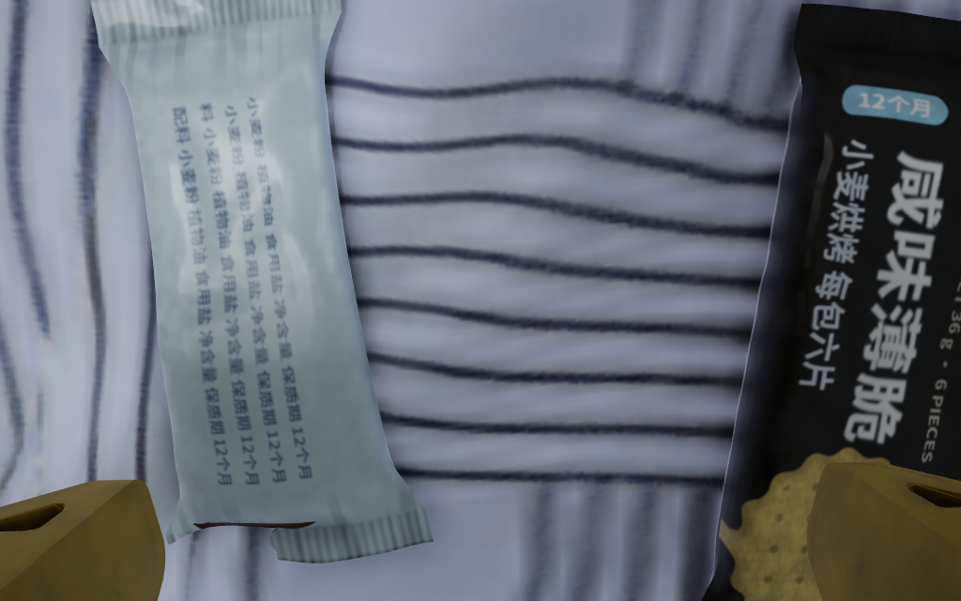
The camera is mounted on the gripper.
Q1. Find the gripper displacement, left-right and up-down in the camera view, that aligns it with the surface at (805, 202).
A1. 0.056 metres to the right, 0.014 metres up

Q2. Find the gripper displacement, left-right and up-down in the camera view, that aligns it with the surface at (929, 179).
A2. 0.077 metres to the right, 0.017 metres up

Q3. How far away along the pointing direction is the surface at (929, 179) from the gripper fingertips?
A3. 0.058 metres

